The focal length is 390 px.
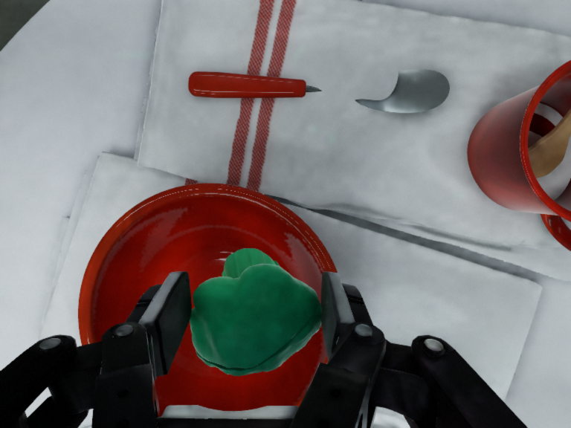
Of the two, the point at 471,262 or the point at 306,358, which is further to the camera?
the point at 471,262

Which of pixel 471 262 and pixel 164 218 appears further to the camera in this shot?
pixel 471 262

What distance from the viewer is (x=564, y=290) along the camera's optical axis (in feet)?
0.940

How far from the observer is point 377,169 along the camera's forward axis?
277 millimetres

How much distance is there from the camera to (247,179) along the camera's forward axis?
0.916 ft

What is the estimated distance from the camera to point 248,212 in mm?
246

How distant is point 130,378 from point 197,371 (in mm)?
201

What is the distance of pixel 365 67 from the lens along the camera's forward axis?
273mm

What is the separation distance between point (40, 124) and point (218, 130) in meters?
0.134

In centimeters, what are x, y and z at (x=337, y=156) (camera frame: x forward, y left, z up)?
(27.9, -3.7, 4.1)

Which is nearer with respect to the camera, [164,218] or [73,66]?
[164,218]

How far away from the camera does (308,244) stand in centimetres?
23.1

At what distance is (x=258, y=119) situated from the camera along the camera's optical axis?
27.8 centimetres

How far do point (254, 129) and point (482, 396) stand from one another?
0.736 feet

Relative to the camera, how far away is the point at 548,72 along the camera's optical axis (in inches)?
10.64

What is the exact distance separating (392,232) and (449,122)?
0.285ft

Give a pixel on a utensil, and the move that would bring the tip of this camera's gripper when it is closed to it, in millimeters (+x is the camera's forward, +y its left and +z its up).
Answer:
[256,86], offset (110, 8, 120)

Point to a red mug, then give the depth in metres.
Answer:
[502, 168], 0.231 metres

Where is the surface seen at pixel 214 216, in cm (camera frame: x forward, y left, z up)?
(25.8, 4.7, -0.2)
